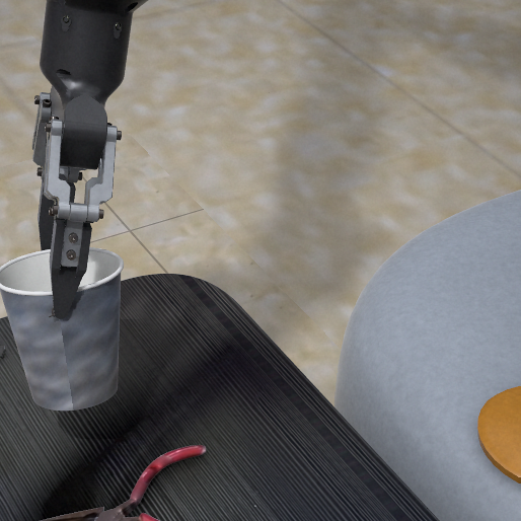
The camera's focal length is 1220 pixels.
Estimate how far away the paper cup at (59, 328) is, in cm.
73.4
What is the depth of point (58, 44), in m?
0.679
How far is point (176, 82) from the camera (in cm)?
173.9
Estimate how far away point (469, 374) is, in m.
0.860
